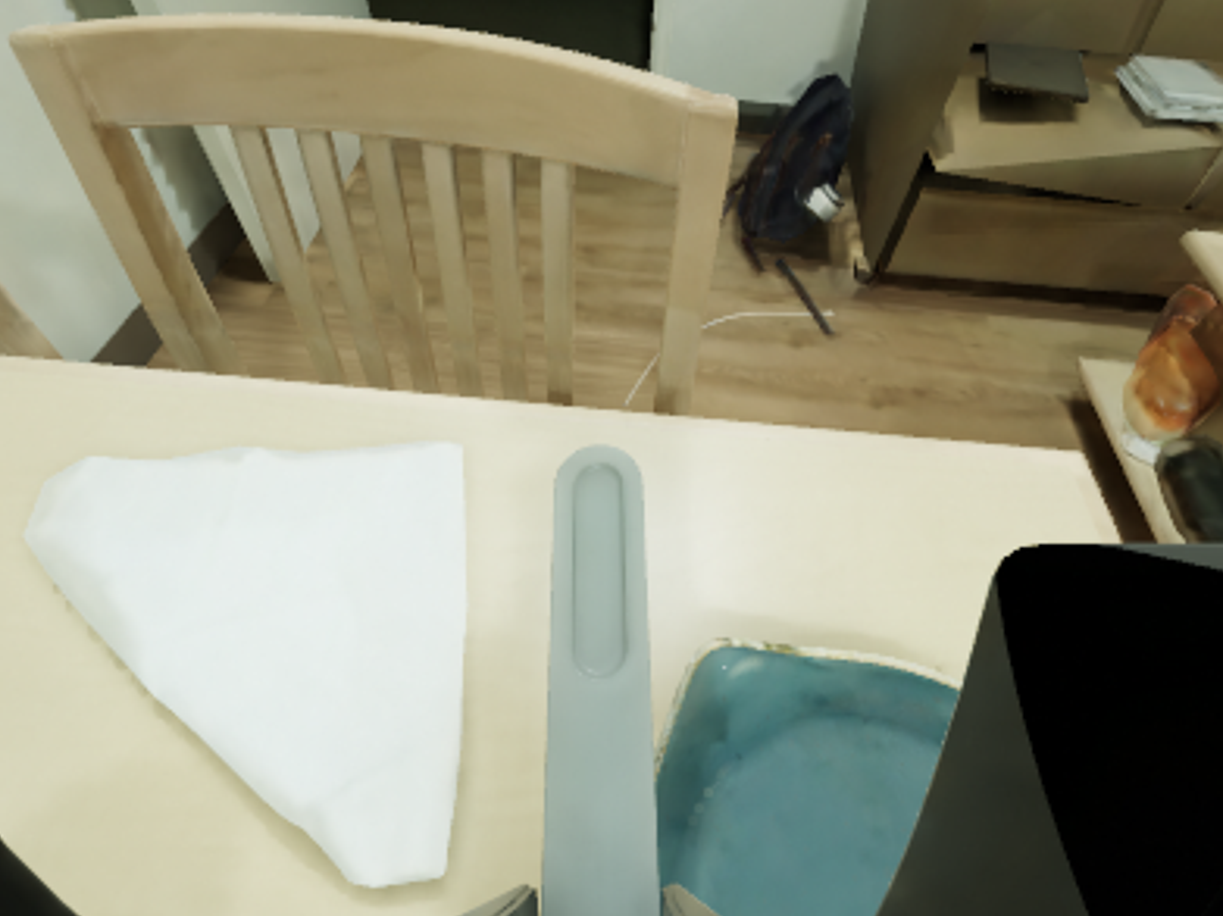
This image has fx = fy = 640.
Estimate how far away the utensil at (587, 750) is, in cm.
11.0
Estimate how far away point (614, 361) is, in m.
1.471
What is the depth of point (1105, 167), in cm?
138.1
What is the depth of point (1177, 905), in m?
0.023
